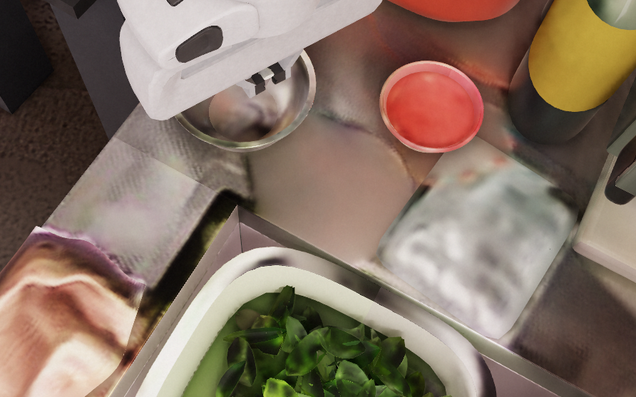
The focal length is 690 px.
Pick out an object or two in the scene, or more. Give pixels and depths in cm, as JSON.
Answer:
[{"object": "small red dish", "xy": [426, 115], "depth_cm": 63.2}, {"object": "yellow bottle", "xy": [632, 6], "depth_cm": 49.9}]

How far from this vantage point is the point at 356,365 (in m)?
0.586

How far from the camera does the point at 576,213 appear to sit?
2.072 feet

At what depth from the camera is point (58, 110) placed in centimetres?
156.2

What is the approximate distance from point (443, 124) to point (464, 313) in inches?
6.74

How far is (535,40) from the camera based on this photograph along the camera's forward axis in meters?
0.608

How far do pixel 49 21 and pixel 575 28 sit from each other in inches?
56.37

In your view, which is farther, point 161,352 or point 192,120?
point 192,120

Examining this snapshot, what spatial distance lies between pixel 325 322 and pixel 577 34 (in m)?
0.326

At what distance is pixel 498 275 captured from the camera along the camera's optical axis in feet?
1.932

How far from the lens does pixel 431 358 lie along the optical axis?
2.047 ft

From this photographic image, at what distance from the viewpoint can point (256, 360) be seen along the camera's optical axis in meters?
0.613

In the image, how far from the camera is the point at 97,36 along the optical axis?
0.952m

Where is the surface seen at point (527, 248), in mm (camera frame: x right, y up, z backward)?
(182, -43, -602)

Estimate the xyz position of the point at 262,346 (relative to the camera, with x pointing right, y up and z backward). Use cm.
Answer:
(-4.8, -12.8, -59.9)

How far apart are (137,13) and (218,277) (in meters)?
0.252

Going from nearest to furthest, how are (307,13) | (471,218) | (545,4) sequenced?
(307,13), (471,218), (545,4)
